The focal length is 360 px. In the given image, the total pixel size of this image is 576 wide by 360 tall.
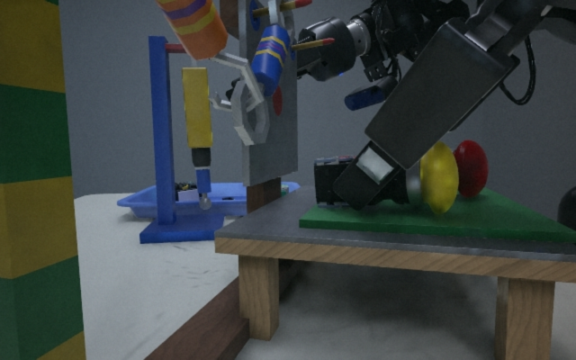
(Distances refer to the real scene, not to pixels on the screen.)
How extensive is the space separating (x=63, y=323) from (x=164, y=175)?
1.106 ft

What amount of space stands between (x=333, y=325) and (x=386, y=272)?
0.104 m

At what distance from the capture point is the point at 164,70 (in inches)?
16.33

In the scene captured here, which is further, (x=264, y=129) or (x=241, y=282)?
(x=241, y=282)

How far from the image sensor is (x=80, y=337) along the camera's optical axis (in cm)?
11.0

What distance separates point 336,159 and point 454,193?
0.068m

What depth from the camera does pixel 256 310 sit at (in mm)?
200

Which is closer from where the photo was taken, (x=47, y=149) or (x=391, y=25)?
(x=47, y=149)

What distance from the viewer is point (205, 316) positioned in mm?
205

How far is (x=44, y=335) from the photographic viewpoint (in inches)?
3.87

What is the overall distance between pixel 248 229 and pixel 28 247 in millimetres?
112

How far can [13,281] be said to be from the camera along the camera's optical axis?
0.295 feet

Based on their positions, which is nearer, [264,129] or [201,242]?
[264,129]

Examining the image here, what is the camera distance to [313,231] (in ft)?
0.616

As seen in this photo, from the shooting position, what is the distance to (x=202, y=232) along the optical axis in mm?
404

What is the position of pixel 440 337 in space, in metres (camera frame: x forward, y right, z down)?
(0.203, 0.087, 0.090)

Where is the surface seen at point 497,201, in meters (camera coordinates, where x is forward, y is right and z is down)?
(0.244, 0.143, 0.014)
